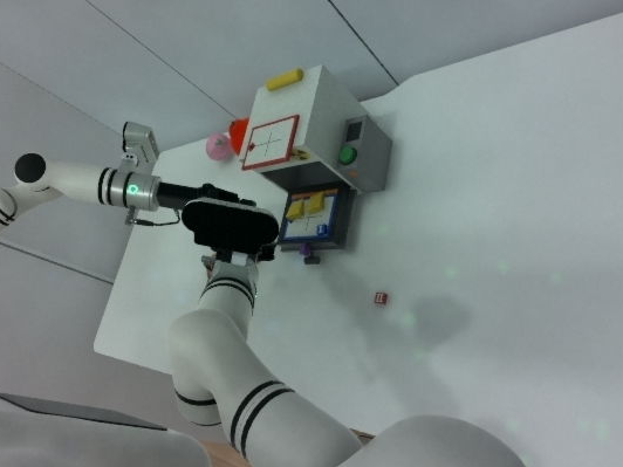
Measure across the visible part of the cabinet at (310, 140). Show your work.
Real size ≈ 27.8 cm
Opposite edges: (280, 74), (351, 228)
Size in pixels = √((351 − 280)² + (228 − 74)²) = 170 px
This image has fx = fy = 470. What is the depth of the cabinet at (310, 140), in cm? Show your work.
Depth = focal length × real size / size in pixels = 470 × 27.8 / 170 = 76.9 cm
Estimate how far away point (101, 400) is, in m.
1.349
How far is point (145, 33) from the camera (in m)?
0.915
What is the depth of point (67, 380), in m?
1.275
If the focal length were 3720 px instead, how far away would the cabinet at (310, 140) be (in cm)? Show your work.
Depth = focal length × real size / size in pixels = 3720 × 27.8 / 170 = 608.3 cm
